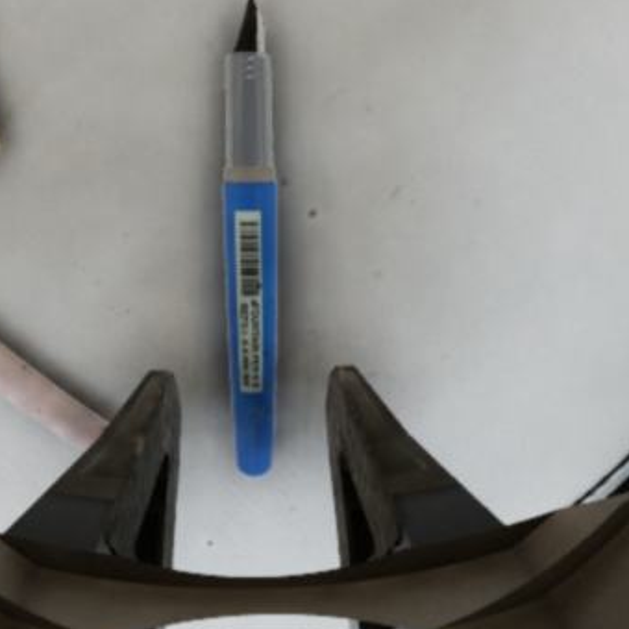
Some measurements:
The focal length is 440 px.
Prompt: What distance is the blue pen located at (254, 248) from the camera at?
Response: ~94 millimeters.

Prompt: how far away is the blue pen located at (254, 248) from point (618, 406)
Response: ~154 millimeters.

Prompt: Check the photo: how much farther is point (302, 400) than point (404, 524)?
Response: ~65 millimeters.

Prompt: In this image, which is closer: point (628, 160) or point (317, 61)?
Response: Point (317, 61).

